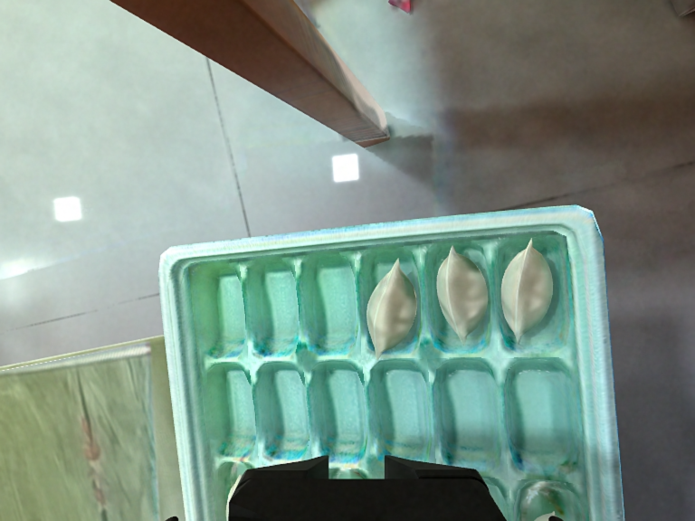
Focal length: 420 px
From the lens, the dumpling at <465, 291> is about 8.3 inches away.
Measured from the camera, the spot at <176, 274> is 9.8 inches away.
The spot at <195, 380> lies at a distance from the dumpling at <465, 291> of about 6.7 inches.
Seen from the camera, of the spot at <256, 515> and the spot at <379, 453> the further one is the spot at <379, 453>.
